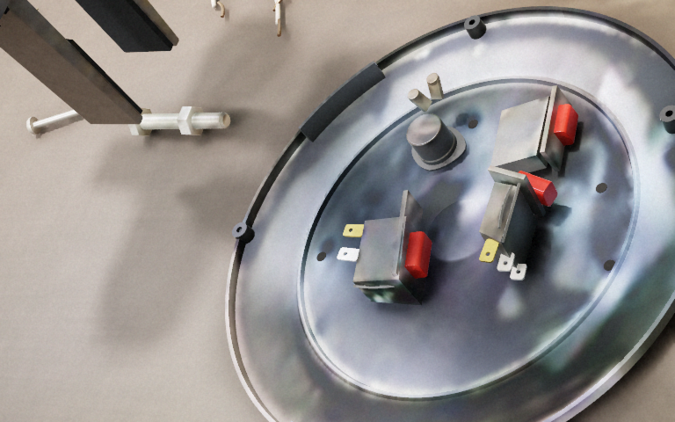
camera range to the rocker switch at 555,119	509mm.
closer to camera (the silver screw at 33,127 vs the grey switch block at 402,244)	The grey switch block.
range to the spot at pixel 120,212	635mm.
depth to the silver bolt at 195,121	626mm.
viewer distance to the grey flanged cylinder at 431,149	533mm.
the spot at pixel 506,218 camera range	479mm.
the spot at pixel 570,81 compared to the spot at pixel 266,7, nearer	The spot at pixel 570,81.
